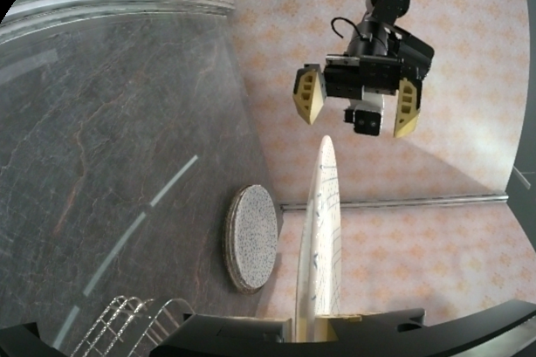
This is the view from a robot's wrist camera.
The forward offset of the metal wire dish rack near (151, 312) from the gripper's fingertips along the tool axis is 5.4 centimeters.
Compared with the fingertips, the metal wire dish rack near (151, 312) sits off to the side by 12.0 centimeters left.
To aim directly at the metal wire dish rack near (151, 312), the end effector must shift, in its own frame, down.
